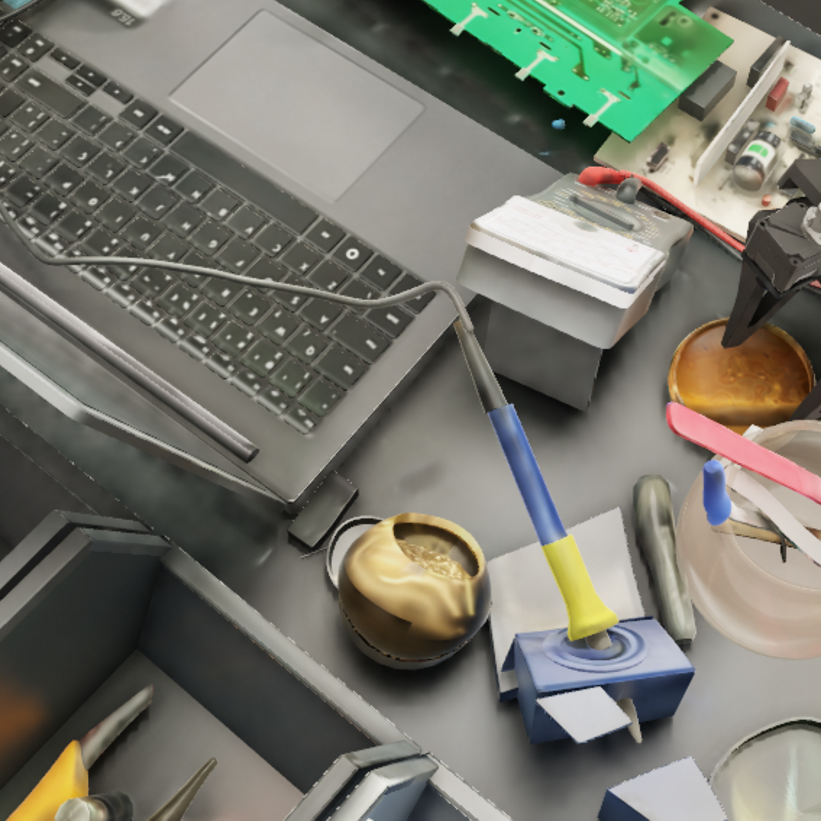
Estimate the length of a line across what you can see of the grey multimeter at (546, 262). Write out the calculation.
Physical size ≈ 8.8 cm
Opposite edges: (478, 218), (637, 321)
Size in pixels = √((637 - 478)² + (321 - 218)²) = 189 px
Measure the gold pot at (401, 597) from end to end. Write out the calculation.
Physical size ≈ 7.1 cm
Opposite edges: (343, 625), (483, 555)
Size in pixels = √((483 - 343)² + (625 - 555)²) = 157 px
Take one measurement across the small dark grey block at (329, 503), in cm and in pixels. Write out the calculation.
Physical size ≈ 3.9 cm
Opposite edges: (299, 544), (347, 479)
Size in pixels = √((347 - 299)² + (544 - 479)²) = 81 px
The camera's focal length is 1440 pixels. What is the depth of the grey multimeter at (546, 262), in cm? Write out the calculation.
Depth = focal length · physical size / size in pixels = 1440 · 8.8 / 189 = 67.0 cm
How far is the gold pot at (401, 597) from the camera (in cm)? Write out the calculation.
Depth = focal length · physical size / size in pixels = 1440 · 7.1 / 157 = 65.1 cm
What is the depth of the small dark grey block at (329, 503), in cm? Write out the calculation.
Depth = focal length · physical size / size in pixels = 1440 · 3.9 / 81 = 69.3 cm
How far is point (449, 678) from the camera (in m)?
0.666
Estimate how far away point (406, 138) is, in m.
0.794
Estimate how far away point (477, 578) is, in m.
0.628
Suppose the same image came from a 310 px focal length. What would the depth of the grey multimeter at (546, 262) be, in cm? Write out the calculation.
Depth = focal length · physical size / size in pixels = 310 · 8.8 / 189 = 14.4 cm
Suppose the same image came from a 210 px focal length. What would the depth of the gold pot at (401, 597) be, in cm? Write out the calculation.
Depth = focal length · physical size / size in pixels = 210 · 7.1 / 157 = 9.5 cm
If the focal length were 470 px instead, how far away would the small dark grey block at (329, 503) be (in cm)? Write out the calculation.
Depth = focal length · physical size / size in pixels = 470 · 3.9 / 81 = 22.6 cm
